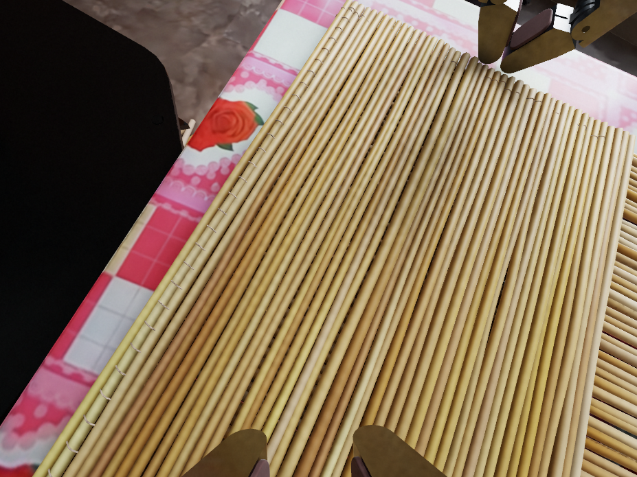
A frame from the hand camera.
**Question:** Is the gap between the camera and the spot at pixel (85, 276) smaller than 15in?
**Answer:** yes

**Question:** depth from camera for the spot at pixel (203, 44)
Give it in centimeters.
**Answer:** ~63.9cm

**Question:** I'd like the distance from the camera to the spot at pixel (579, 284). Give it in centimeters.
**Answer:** ~22.3cm

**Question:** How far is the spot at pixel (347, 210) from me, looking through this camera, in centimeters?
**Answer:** ~21.5cm

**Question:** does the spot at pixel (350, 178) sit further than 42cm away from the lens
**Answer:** no

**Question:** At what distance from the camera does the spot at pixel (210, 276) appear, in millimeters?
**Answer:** ~191mm

